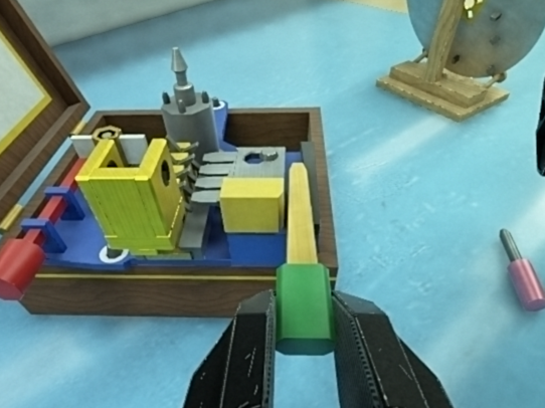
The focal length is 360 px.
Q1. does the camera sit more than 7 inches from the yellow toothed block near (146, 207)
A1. No.

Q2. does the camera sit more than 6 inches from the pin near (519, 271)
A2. Yes.

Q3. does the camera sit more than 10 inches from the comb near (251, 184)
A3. No.

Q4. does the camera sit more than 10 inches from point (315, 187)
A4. No.

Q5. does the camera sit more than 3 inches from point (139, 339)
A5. Yes.

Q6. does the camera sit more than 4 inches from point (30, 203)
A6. Yes.

